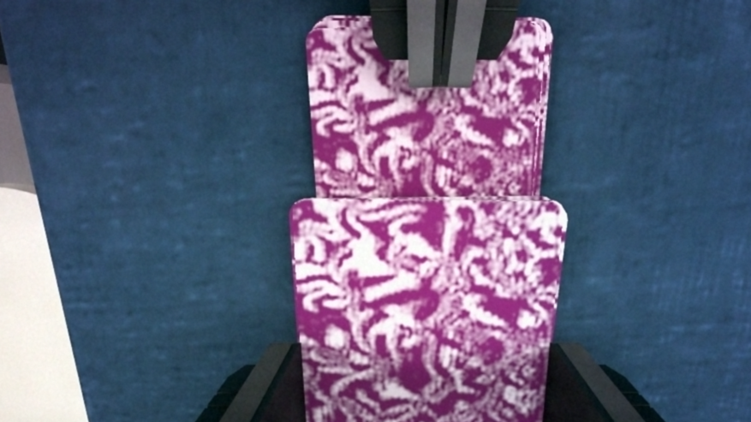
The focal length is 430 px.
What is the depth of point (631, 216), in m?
0.12
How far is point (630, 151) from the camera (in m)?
0.12
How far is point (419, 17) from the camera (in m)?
0.08
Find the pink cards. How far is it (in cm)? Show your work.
Position in the image: (388, 366)
Opposite edges: (301, 344), (549, 344)
Size in the image = 549 - 301 = 248 px
True size ≈ 5.7 cm
Distance = focal length · true size / size in the image = 430 · 5.7 / 248 = 9.9 cm
